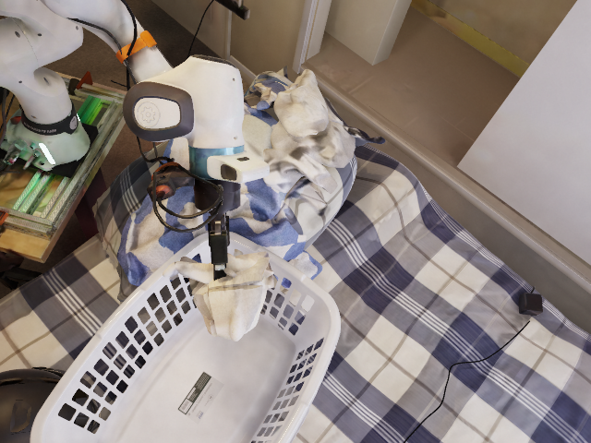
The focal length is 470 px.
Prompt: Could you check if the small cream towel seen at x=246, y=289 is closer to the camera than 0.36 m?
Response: no

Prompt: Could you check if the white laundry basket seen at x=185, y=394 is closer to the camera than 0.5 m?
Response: no

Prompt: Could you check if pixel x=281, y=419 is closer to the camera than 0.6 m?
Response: no

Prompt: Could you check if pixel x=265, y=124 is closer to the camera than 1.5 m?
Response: yes

